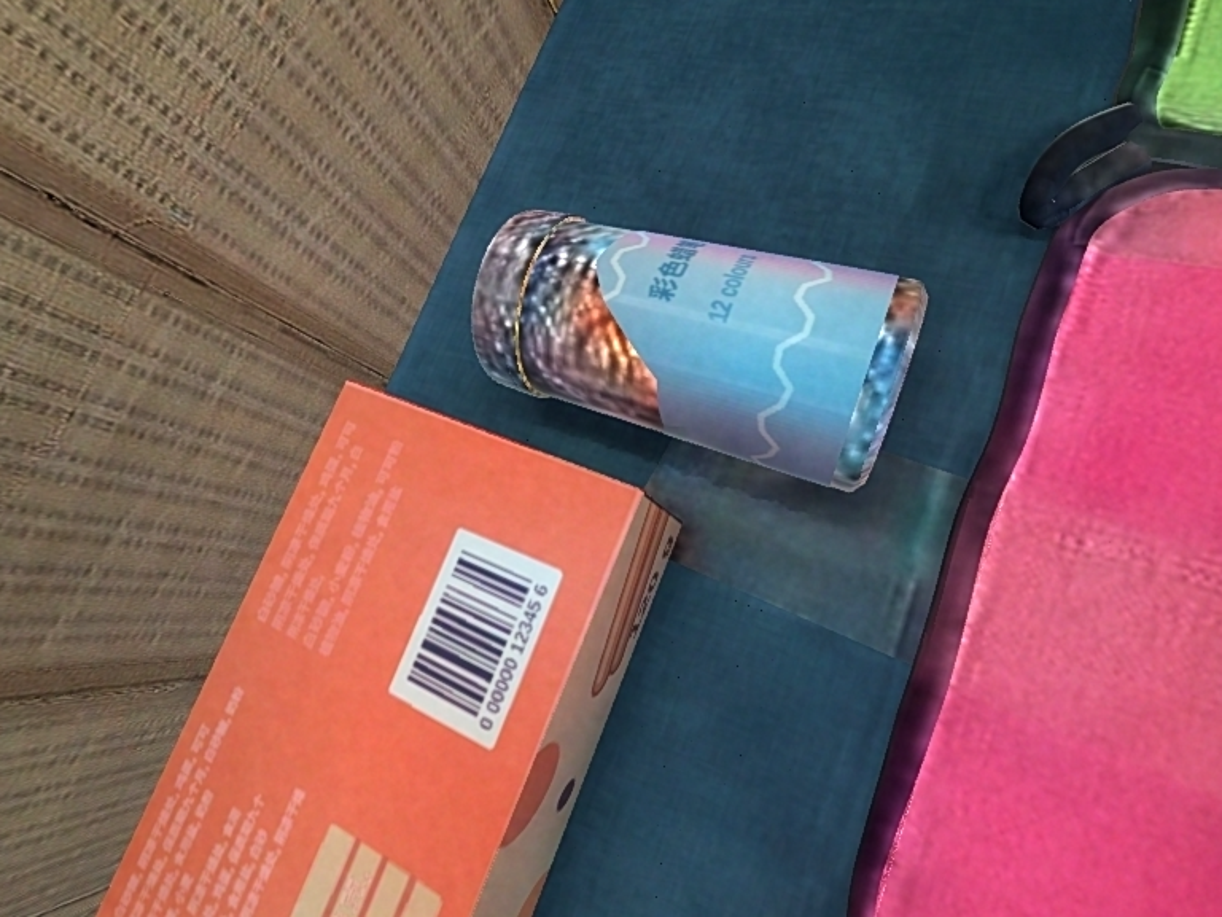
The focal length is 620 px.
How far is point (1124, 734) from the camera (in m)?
0.142
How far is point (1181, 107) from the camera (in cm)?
17.4
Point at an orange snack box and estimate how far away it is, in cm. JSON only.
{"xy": [424, 702], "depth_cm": 14.0}
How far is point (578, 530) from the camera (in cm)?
14.0
